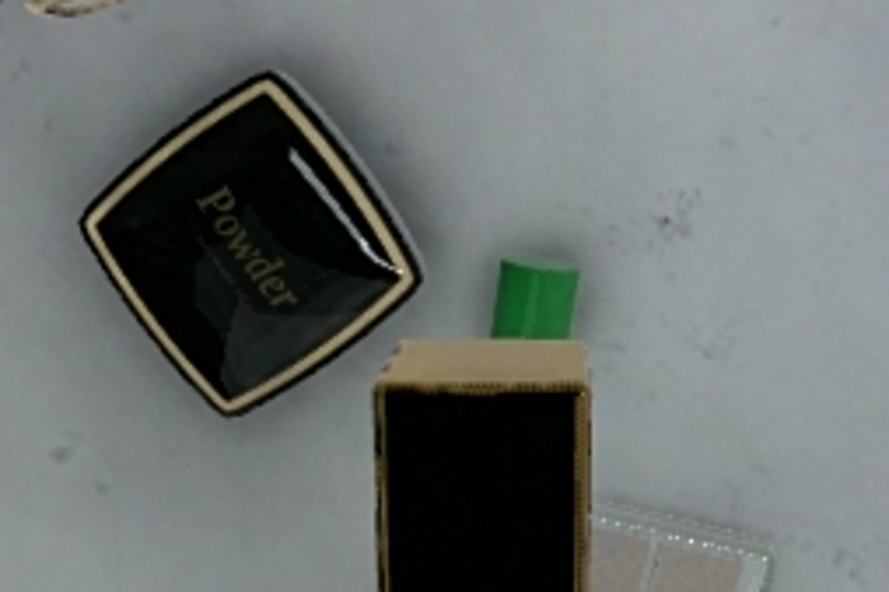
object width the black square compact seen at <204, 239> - 6.8 cm
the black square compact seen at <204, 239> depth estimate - 30.3 cm
